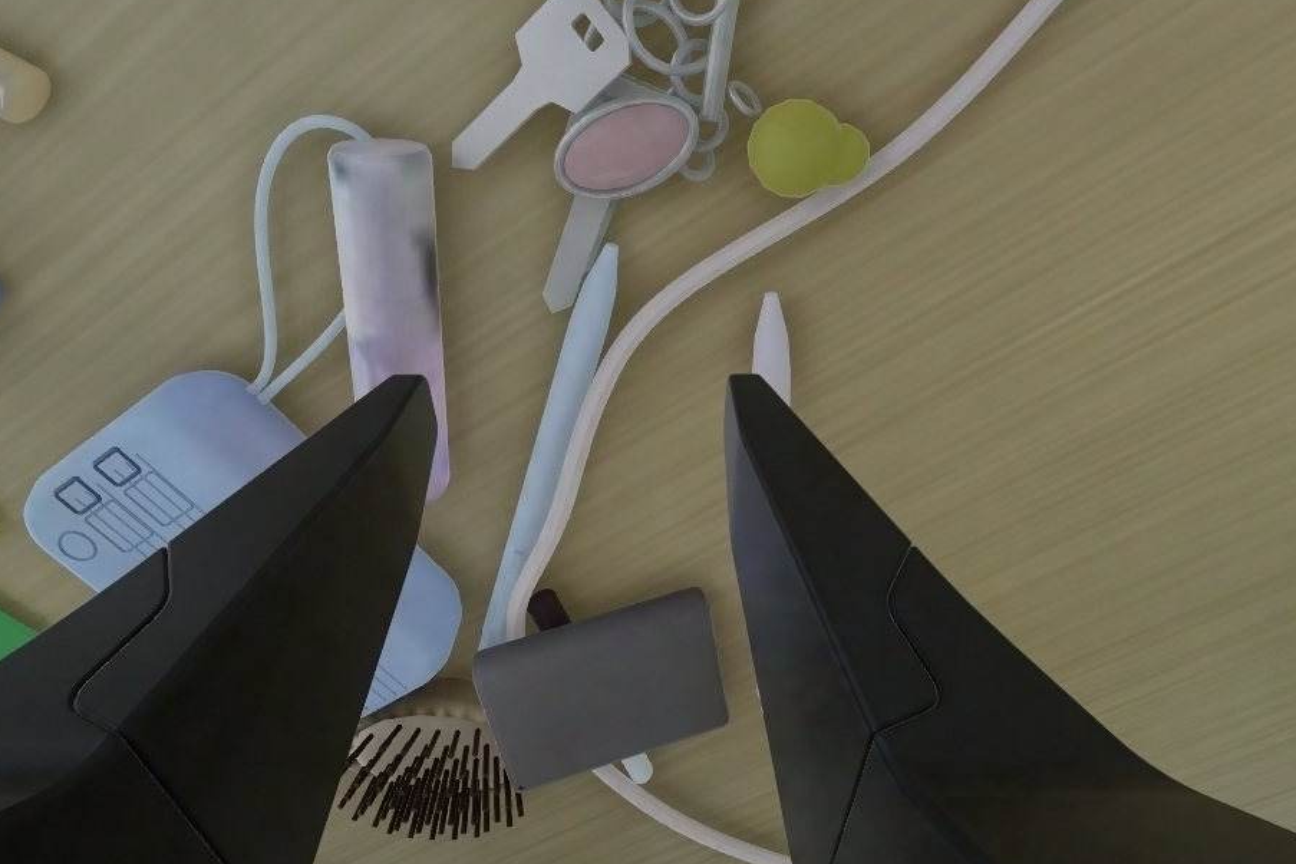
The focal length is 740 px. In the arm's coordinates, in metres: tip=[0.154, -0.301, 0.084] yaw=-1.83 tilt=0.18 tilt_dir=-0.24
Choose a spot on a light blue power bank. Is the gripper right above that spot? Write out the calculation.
Light blue power bank: pixel (167, 480)
Where the gripper would land: (616, 217)
Offset right in the picture ≈ -0.110 m
Offset up in the picture ≈ -0.059 m
Picture right, in the arm's axes = (cos(yaw), sin(yaw)) = (cos(-1.83), sin(-1.83)) = (-0.256, -0.967)
Picture up, in the arm's axes = (-sin(yaw), cos(yaw)) = (0.967, -0.256)
Move = offset right · picture right + offset up · picture up = -0.110 · (-0.256, -0.967) + (-0.059) · (0.967, -0.256) = (-0.029, 0.121) m
New position = tip + move = (0.154, -0.301) + (-0.029, 0.121) = (0.125, -0.180) m
Length of the move = √((-0.029)² + 0.121²) = 0.124 m
Lined up (within 0.02 m)? 0.124 ≥ 0.02, so no
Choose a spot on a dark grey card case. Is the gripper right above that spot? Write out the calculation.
Dark grey card case: pixel (629, 708)
Where the gripper would land: (616, 217)
Offset right in the picture ≈ 0.002 m
Offset up in the picture ≈ -0.149 m
Picture right, in the arm's axes = (cos(yaw), sin(yaw)) = (cos(-1.83), sin(-1.83)) = (-0.256, -0.967)
Picture up, in the arm's axes = (-sin(yaw), cos(yaw)) = (0.967, -0.256)
Move = offset right · picture right + offset up · picture up = 0.002 · (-0.256, -0.967) + (-0.149) · (0.967, -0.256) = (-0.145, 0.036) m
New position = tip + move = (0.154, -0.301) + (-0.145, 0.036) = (0.009, -0.265) m
Length of the move = √((-0.145)² + 0.036²) = 0.149 m
Lined up (within 0.02 m)? 0.149 ≥ 0.02, so no
